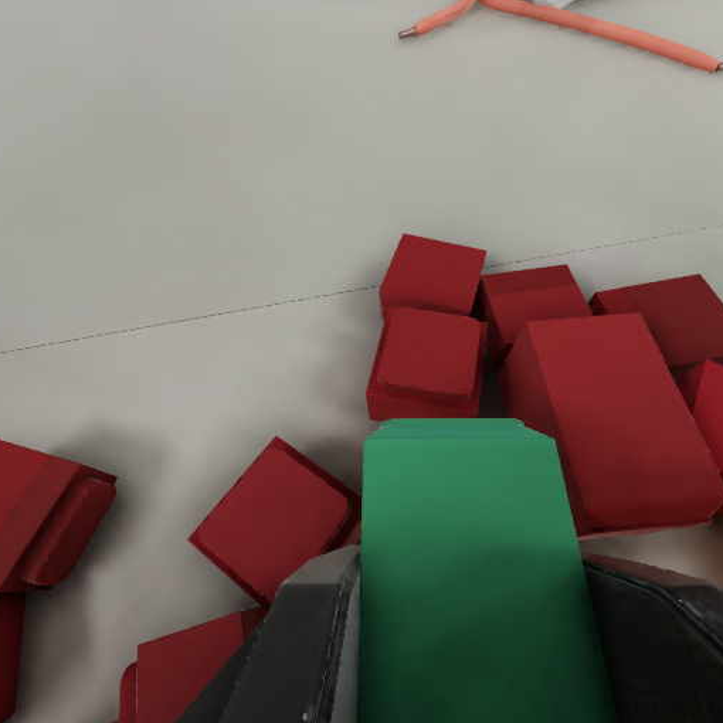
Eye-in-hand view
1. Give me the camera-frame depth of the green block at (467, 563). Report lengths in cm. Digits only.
4.9
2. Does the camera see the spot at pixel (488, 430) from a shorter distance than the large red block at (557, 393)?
yes
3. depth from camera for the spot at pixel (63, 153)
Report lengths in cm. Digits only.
21.3
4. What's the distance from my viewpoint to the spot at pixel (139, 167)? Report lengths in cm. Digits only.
20.2
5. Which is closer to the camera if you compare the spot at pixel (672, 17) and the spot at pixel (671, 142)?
spot at pixel (671, 142)
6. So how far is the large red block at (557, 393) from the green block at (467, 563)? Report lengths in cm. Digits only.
5.3
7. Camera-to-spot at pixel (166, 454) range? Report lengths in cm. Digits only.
12.1
